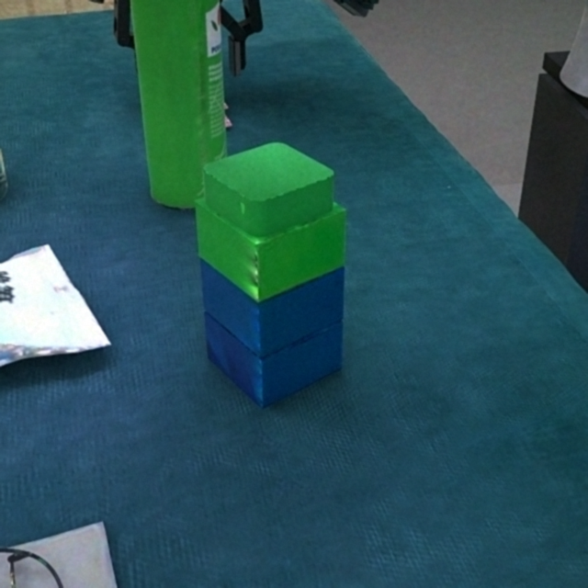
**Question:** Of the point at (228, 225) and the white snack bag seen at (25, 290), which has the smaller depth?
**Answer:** point at (228, 225)

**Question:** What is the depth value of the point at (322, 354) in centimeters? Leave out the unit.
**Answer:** 56.7

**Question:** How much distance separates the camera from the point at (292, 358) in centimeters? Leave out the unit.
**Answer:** 55.1

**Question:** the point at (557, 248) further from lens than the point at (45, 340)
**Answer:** Yes

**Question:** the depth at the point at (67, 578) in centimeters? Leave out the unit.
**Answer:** 44.9

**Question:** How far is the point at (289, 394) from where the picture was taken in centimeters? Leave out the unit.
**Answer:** 56.6

